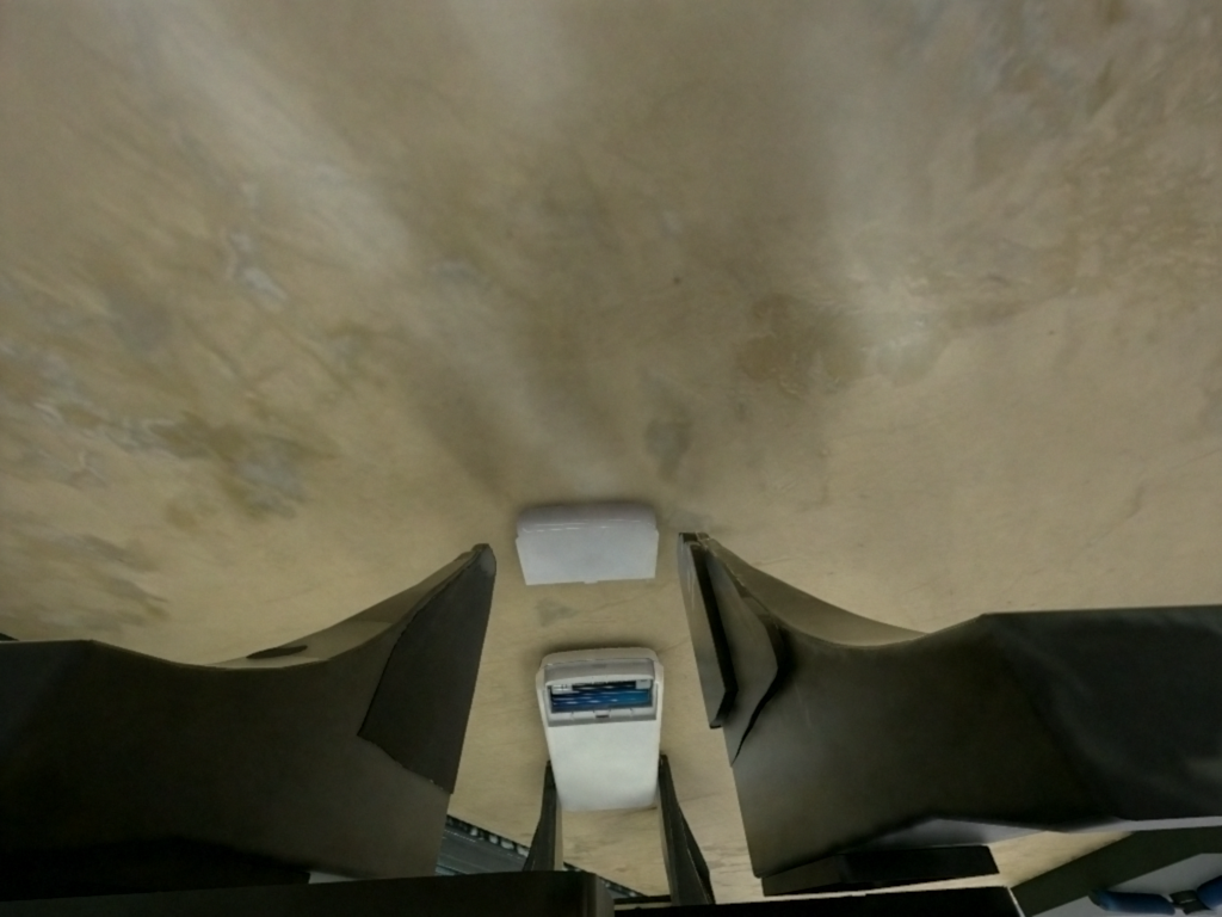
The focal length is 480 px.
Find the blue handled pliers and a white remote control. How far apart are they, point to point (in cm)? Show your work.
Blue handled pliers: pixel (1209, 902), depth ≈ 42.8 cm
White remote control: pixel (621, 759), depth ≈ 23.8 cm
Difference in the image plane ≈ 58.0 cm
Depth difference = 42.8 - 23.8 = 19.0 cm
Total distance = sqrt(difference in the image plane^2 + depth difference^2) = sqrt(58.0^2 + 19.0^2) = 61.0 cm
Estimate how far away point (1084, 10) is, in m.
0.09
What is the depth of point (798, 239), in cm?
11.6
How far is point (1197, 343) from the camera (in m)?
0.14
